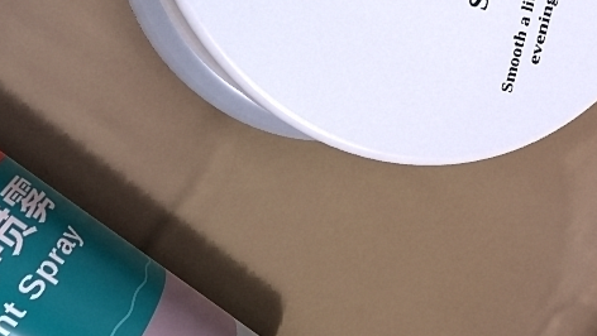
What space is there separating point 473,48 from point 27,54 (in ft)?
0.286

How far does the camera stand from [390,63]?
68 millimetres

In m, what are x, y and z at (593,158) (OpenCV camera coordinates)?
(0.075, -0.003, 0.154)

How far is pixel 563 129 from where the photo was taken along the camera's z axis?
15.1 cm

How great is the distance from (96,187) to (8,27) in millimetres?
35

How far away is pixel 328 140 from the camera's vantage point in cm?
6.8

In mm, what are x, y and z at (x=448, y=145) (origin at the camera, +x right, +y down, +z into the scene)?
(18, -3, 71)

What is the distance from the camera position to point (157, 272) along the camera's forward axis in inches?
4.45

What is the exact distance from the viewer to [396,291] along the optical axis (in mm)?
148

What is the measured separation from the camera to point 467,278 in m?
0.153

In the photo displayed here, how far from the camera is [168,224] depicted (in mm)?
131

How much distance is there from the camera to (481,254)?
0.499ft

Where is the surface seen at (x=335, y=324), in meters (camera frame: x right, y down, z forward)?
(0.009, 0.036, 0.146)

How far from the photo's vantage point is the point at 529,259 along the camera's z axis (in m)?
0.156
